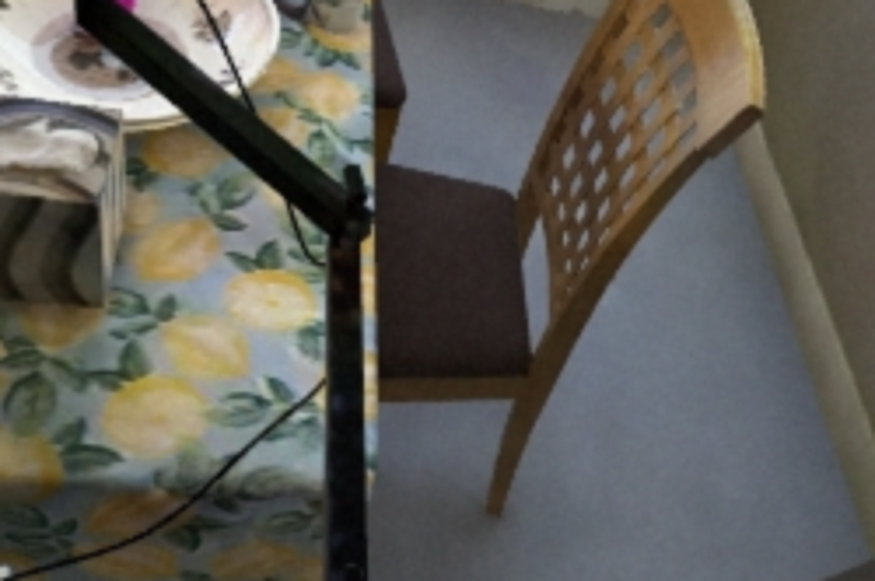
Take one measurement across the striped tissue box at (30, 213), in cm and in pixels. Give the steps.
Actual size ≈ 16.7 cm
Edge pixels: (20, 300), (45, 101)
Apparent size = √((45 - 20)² + (300 - 101)²) = 201 px
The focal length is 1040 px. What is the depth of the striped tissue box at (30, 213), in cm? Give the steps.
Distance = focal length · actual size / apparent size = 1040 · 16.7 / 201 = 86.4 cm
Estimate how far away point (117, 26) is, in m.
0.69
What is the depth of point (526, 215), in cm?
163.4
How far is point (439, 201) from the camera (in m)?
1.54
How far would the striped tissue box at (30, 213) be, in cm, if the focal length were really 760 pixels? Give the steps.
Distance = focal length · actual size / apparent size = 760 · 16.7 / 201 = 63.1 cm
